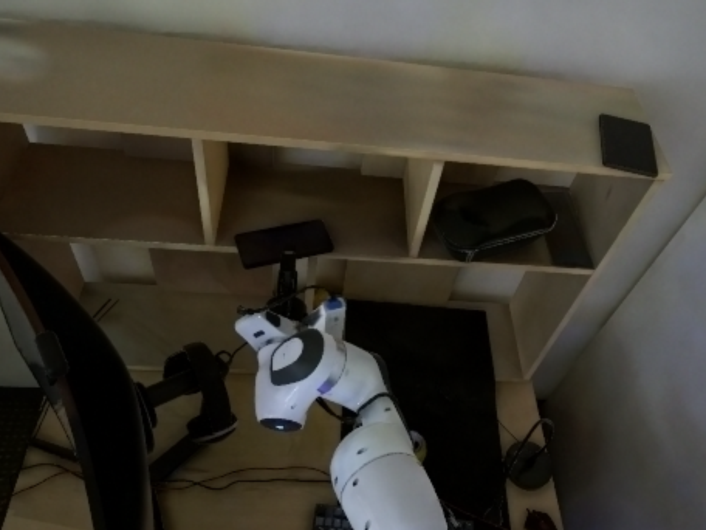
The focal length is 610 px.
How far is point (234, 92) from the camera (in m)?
1.029
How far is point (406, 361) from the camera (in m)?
1.624
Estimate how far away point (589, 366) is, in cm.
203.4
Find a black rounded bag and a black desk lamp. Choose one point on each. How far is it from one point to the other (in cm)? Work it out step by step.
Black rounded bag: pixel (488, 233), depth ≈ 116.2 cm
Black desk lamp: pixel (541, 465), depth ≈ 150.4 cm
Offset in the image plane ≈ 57.5 cm
Depth offset = 150.4 − 116.2 = 34.2 cm
Straight-line distance = √(offset in the image plane² + depth offset²) = √(57.5² + 34.2²) = 66.9 cm
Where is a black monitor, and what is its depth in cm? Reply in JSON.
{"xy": [93, 409], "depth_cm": 89.5}
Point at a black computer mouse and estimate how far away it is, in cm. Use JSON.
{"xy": [539, 519], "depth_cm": 141.0}
